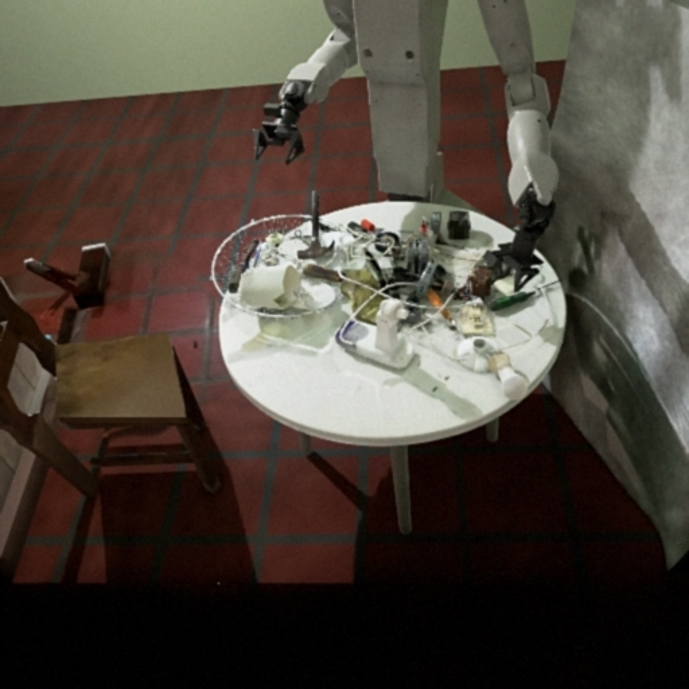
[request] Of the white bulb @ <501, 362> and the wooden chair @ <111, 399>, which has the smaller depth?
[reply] The white bulb
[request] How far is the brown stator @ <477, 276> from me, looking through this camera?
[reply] 1.81 m
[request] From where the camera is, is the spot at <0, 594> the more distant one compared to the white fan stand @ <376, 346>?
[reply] Yes
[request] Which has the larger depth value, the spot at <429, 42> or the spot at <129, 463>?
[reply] The spot at <129, 463>
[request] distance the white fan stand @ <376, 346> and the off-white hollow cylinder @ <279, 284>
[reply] 0.31 m
